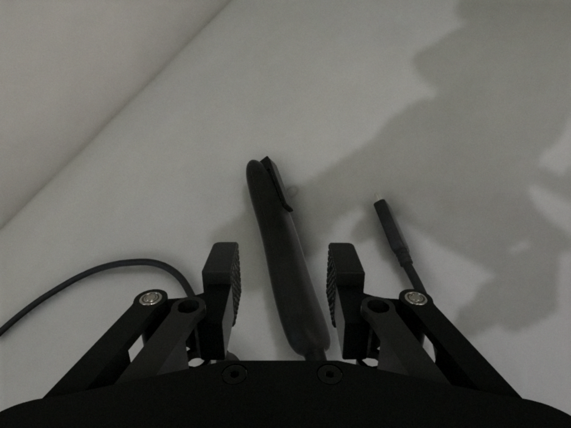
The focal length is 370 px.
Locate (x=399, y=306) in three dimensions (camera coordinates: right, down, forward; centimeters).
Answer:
(2.7, 2.2, 8.7)

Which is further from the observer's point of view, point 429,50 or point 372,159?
point 429,50

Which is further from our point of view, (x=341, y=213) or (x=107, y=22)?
(x=107, y=22)

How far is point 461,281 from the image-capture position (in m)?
0.17

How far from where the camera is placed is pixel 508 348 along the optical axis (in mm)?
150

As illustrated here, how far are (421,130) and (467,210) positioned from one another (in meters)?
0.07

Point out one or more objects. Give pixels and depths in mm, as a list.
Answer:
- black data cable [137,263]: 238 mm

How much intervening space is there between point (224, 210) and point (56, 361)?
140mm

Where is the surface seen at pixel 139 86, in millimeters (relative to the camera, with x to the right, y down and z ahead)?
(-158, -138, 397)

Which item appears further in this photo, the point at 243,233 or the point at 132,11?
the point at 132,11

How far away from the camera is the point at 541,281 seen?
6.25 inches

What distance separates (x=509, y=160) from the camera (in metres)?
0.20

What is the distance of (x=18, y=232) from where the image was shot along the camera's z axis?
0.33 metres

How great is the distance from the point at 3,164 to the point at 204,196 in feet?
0.67

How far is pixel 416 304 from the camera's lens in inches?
3.35

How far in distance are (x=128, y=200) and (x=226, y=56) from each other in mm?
181

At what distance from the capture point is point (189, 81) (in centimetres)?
37.1

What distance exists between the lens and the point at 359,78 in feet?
0.92
